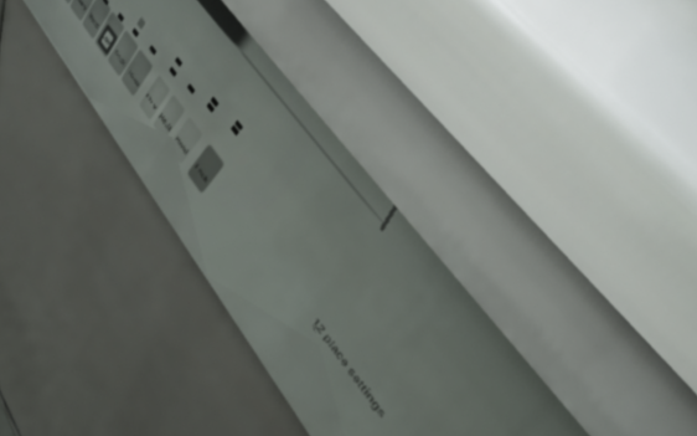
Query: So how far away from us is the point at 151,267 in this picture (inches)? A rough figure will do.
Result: 17 inches
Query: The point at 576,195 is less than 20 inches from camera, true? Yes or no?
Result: yes
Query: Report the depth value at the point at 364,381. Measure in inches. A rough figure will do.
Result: 13 inches
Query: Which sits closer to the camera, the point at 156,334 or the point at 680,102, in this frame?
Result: the point at 680,102
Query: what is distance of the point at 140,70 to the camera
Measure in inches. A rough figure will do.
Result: 16 inches
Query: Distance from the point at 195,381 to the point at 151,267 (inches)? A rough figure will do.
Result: 3 inches
